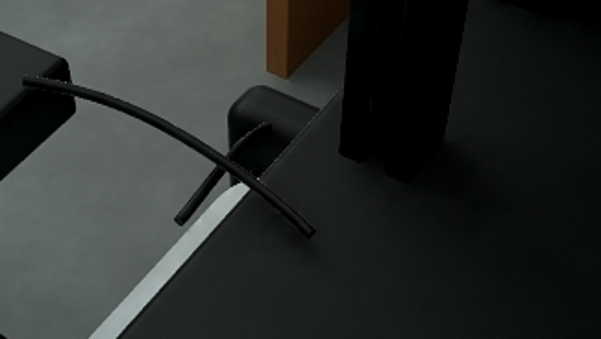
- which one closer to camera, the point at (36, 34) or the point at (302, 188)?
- the point at (302, 188)
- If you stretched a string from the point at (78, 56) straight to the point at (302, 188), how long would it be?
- 58.6cm
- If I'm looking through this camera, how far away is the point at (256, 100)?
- 53.3cm
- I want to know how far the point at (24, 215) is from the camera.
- 85.5cm
